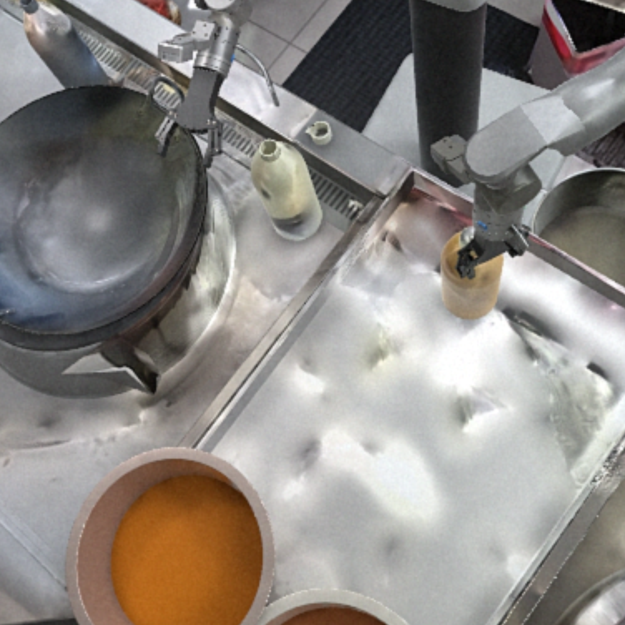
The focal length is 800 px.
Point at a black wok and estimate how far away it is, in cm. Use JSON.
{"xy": [82, 230], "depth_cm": 145.3}
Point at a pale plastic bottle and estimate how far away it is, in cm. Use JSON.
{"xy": [280, 187], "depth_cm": 126.0}
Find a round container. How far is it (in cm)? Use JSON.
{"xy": [142, 574], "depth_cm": 119.7}
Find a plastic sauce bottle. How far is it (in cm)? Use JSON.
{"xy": [47, 19], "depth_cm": 143.7}
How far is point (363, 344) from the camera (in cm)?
135.8
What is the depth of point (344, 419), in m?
1.32
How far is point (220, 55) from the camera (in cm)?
124.8
